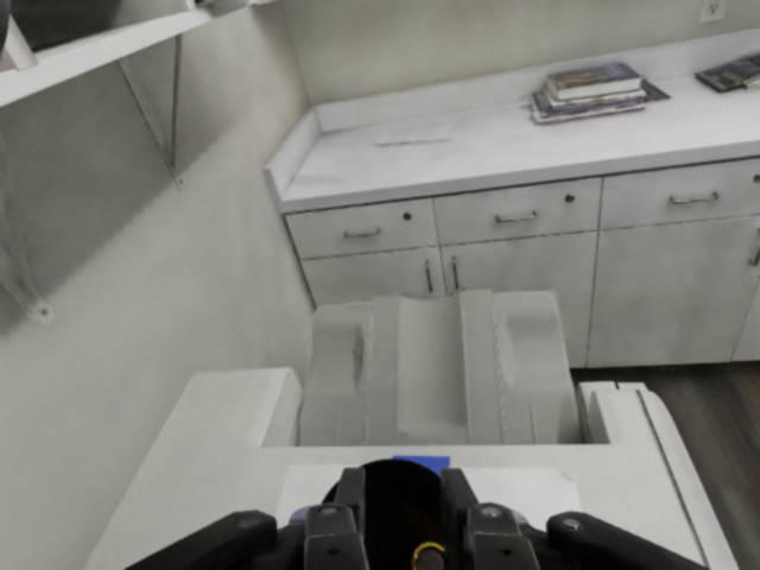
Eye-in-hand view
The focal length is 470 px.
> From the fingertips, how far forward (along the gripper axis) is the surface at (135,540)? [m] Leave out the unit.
0.307
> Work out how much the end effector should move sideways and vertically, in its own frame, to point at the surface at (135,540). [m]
0.245 to the left, 0.156 down
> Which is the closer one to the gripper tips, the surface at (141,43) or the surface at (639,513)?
surface at (639,513)
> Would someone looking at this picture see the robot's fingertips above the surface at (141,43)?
no
